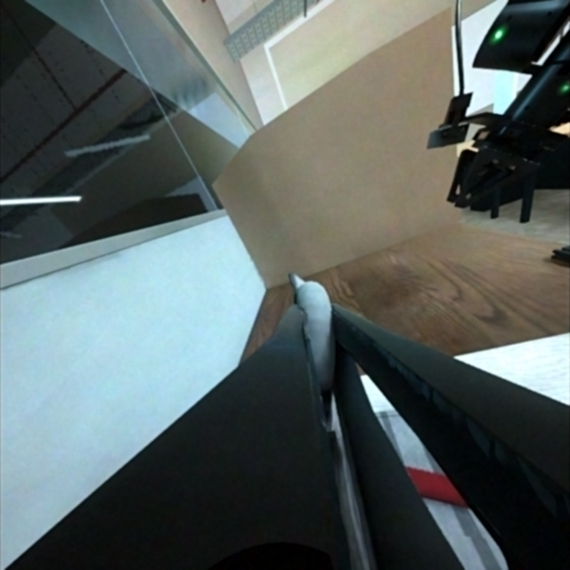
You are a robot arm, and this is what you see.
Input: Is the spot at 26,342 out past 100 millimetres from the camera? Answer yes or no.
Output: Yes
Input: Could you check if the spot at 191,378 is closer to the camera than 600 millimetres? Answer yes or no.
Output: Yes
Input: camera to the spot at 23,451 distance pls
Output: ~165 millimetres
Input: Work out how far the spot at 101,114 is from the spot at 461,85.
Output: ~654 millimetres
